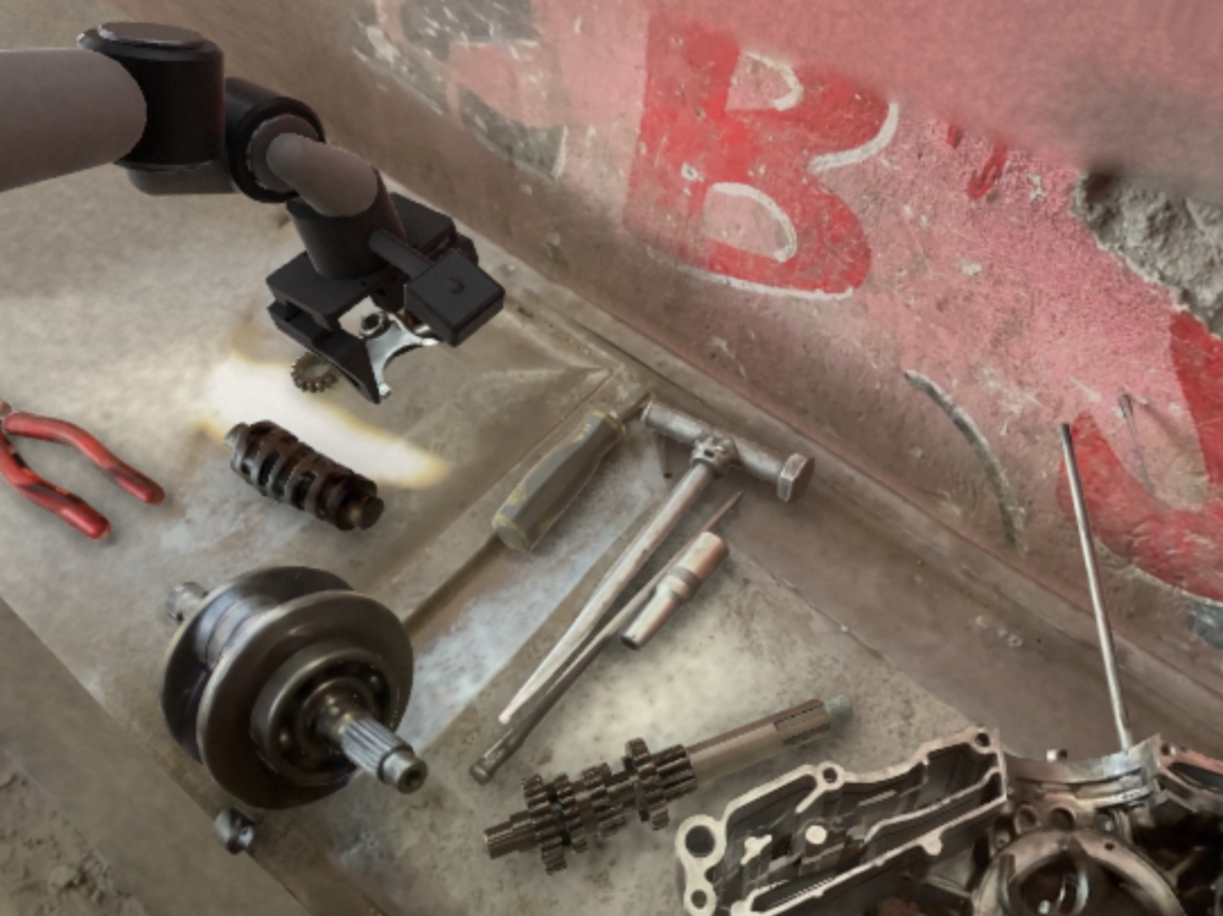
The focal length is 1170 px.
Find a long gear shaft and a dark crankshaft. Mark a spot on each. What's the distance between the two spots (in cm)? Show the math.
Long gear shaft: pixel (542, 820), depth ≈ 59.4 cm
Dark crankshaft: pixel (317, 691), depth ≈ 59.5 cm
Difference in the image plane ≈ 13.2 cm
Depth difference = 59.5 − 59.4 = 0.1 cm
Straight-line distance = √(difference in the image plane² + depth difference²) = √(13.2² + 0.1²) = 13.2 cm
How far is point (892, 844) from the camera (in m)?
0.57
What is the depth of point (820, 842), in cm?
53.5
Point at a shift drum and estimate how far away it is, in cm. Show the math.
Position in the image: (296, 481)
Opposite edges: (225, 433), (376, 523)
Span in pixels = √((376 − 225)² + (523 − 433)²) = 176 px
Physical span ≈ 11.9 cm
Depth = focal length × physical span / span in pixels = 1170 × 11.9 / 176 = 79.1 cm
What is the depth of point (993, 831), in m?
0.59
